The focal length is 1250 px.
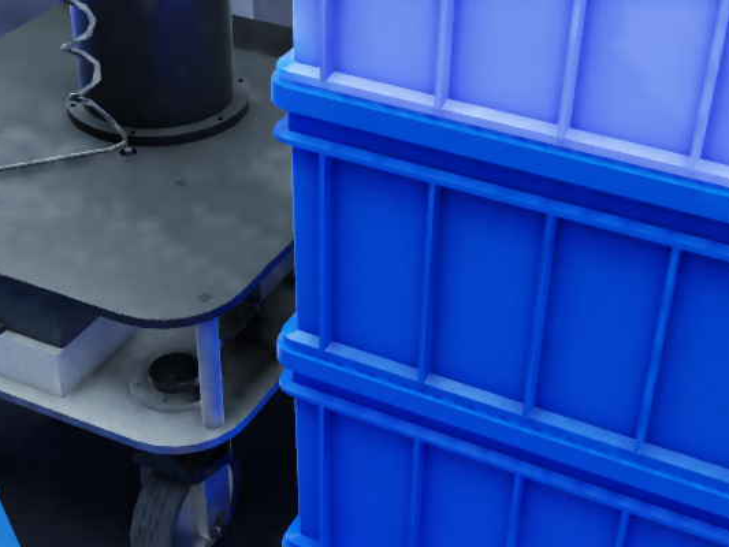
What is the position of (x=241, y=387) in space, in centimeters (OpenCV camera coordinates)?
(-12.1, 11.2, 123.0)

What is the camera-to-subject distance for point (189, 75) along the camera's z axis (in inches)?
51.54

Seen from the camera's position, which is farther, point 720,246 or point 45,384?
point 45,384

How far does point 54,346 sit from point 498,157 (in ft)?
1.867

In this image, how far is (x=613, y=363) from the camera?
852mm

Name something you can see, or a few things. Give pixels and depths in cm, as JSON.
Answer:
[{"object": "crate", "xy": [465, 245], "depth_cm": 85.6}]

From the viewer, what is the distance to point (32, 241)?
117.2cm

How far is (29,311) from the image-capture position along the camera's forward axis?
1.180 metres

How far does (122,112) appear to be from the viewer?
132.3 centimetres

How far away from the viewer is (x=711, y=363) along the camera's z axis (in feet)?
2.677

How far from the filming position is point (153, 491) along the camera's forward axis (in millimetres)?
1266

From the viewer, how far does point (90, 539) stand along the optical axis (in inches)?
55.76

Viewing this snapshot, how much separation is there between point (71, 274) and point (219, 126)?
0.943ft

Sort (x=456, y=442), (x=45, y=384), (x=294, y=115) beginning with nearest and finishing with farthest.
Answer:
1. (x=294, y=115)
2. (x=456, y=442)
3. (x=45, y=384)

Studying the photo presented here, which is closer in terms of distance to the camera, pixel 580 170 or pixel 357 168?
pixel 580 170

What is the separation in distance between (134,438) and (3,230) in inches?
9.13

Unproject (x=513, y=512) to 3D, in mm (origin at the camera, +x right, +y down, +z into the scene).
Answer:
(113, 182, 952)

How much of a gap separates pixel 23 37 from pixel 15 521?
580 millimetres
